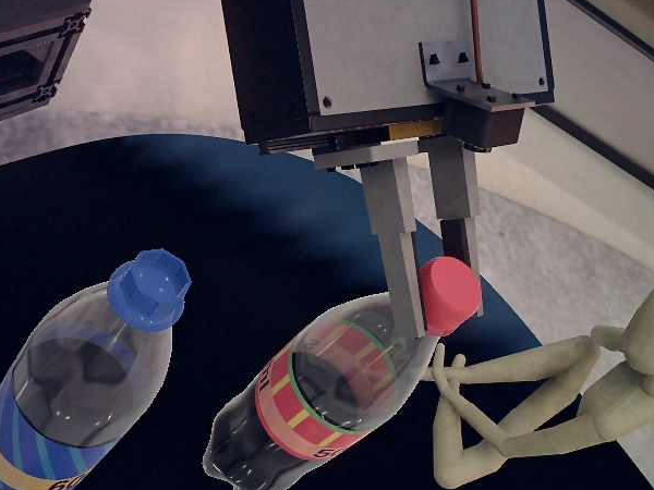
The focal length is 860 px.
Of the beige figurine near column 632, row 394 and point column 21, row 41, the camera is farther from point column 21, row 41.
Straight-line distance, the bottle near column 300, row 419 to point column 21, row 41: 43.9 centimetres.
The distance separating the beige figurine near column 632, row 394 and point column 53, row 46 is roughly 54.3 centimetres.
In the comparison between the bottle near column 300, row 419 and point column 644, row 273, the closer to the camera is the bottle near column 300, row 419.
